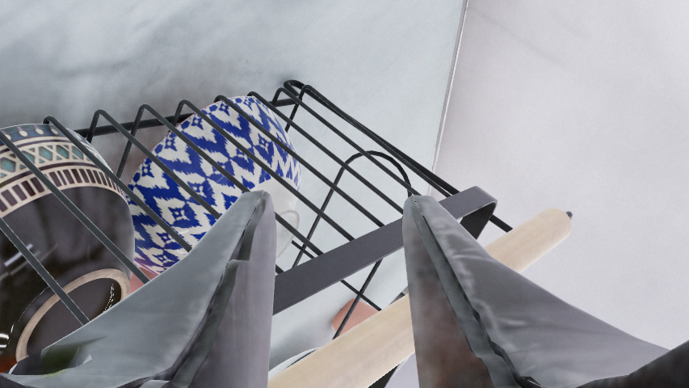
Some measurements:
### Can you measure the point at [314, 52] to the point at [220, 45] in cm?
~9.6 cm

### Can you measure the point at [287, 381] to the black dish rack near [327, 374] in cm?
~1.4 cm

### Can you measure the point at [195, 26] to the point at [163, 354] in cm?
~34.7 cm

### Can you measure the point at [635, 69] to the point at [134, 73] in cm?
~39.6 cm

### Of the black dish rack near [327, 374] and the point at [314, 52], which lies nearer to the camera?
The black dish rack near [327, 374]

